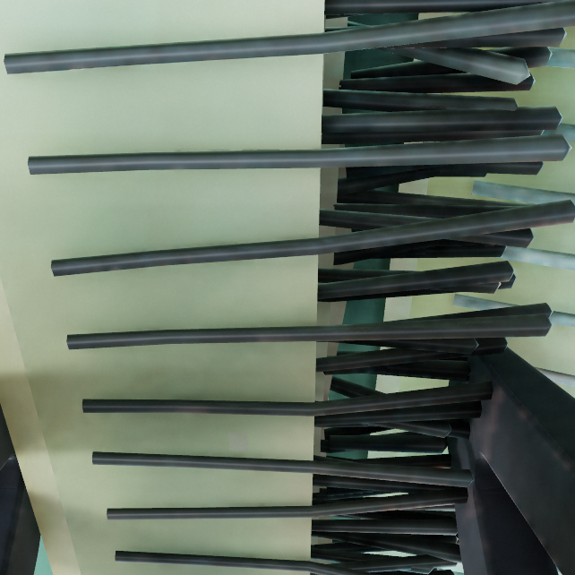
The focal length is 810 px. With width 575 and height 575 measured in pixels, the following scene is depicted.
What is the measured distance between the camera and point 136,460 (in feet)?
0.270

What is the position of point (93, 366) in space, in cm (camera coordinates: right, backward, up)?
(-1.8, -7.6, -0.7)

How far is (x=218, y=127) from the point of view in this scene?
6.1 cm

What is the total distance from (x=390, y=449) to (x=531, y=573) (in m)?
0.020

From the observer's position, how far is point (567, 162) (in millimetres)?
94

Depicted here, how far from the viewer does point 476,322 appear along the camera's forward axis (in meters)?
0.070

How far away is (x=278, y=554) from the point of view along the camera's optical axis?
94 millimetres

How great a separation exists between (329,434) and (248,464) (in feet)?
0.057

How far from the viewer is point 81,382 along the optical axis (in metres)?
0.077

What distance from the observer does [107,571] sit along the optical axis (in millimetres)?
95

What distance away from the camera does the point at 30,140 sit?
0.062 m

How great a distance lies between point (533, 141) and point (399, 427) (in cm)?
3.8

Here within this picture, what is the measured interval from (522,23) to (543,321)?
0.025m

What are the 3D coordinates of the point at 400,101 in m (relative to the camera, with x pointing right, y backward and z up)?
(0.009, -0.065, 0.015)

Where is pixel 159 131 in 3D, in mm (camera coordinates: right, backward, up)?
(-10, -61, 12)

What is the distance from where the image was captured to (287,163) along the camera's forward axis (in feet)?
0.202
